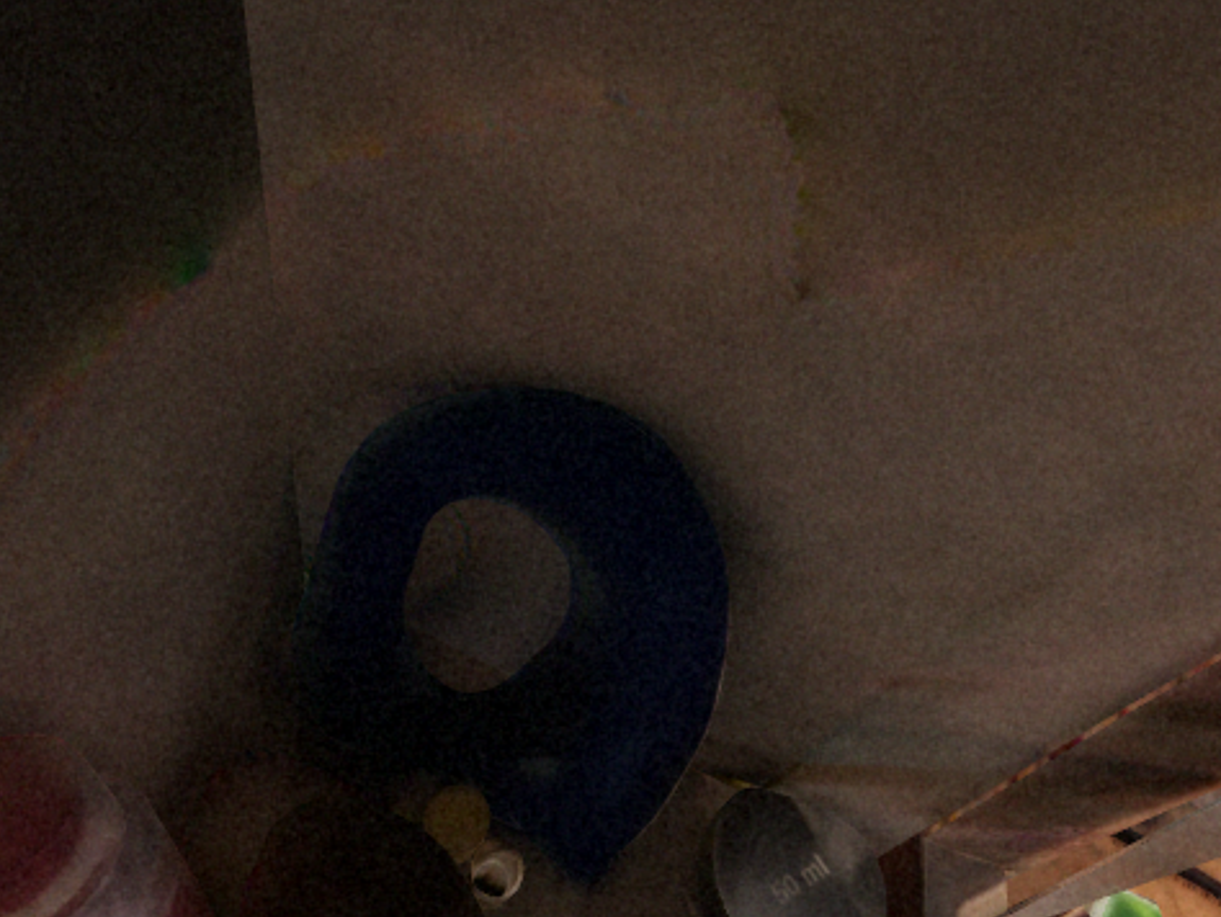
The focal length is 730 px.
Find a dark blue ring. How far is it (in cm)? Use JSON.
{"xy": [547, 779], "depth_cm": 28.9}
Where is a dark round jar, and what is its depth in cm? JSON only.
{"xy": [804, 905], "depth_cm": 28.9}
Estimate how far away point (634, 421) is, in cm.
22.2
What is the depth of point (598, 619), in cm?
24.5
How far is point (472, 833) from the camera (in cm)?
28.7
